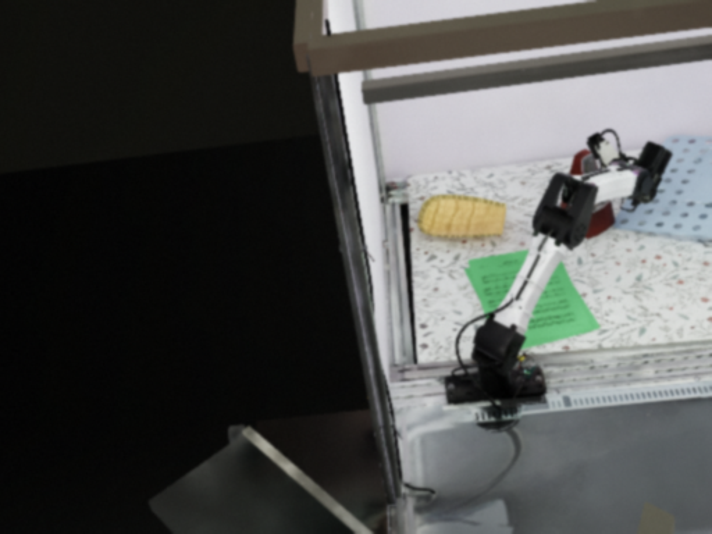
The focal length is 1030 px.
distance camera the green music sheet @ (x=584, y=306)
224 centimeters
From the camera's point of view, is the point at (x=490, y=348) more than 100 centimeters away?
yes
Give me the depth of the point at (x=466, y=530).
184 centimeters
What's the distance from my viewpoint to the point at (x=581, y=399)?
204 centimeters
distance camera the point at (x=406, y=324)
234 centimeters
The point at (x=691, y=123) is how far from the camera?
266 centimeters
